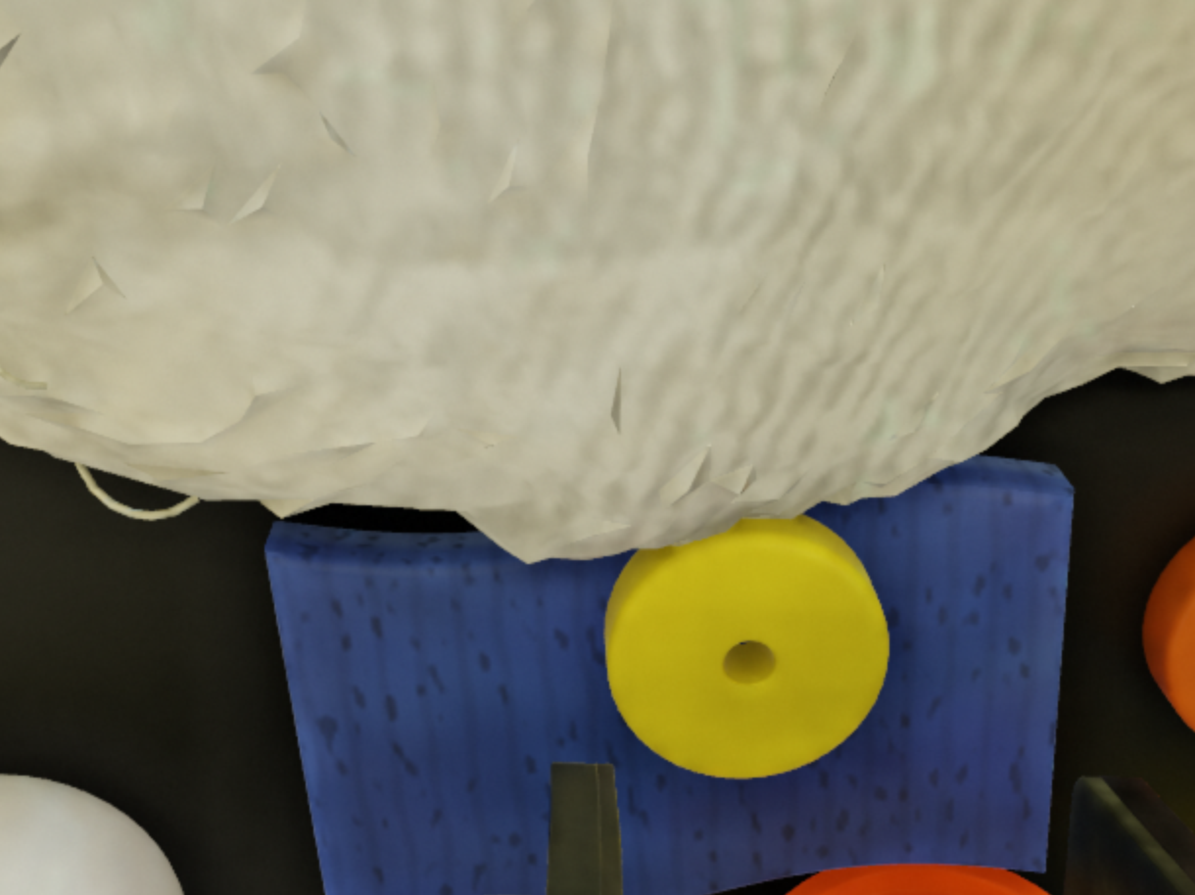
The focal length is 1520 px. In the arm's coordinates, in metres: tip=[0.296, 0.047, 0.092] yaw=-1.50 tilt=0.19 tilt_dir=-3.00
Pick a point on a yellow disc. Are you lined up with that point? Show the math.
Yellow disc: pixel (708, 596)
Where the gripper would land: (790, 693)
Error right in the image: about -0.012 m
Error up in the image: about 0.014 m
Image right, in the arm's axes = (cos(yaw), sin(yaw)) = (cos(-1.50), sin(-1.50)) = (0.071, -0.997)
Image up, in the arm's axes = (-sin(yaw), cos(yaw)) = (0.997, 0.071)
Move = error right * image right + error up * image up = -0.012 * (0.071, -0.997) + 0.014 * (0.997, 0.071) = (0.013, 0.013) m
Goal = tip + move = (0.296, 0.047) + (0.013, 0.013) = (0.309, 0.060) m
Length of the move = sqrt(0.013^2 + 0.013^2) = 0.018 m
Lined up (within 0.02 m)? 0.018 < 0.02, so yes
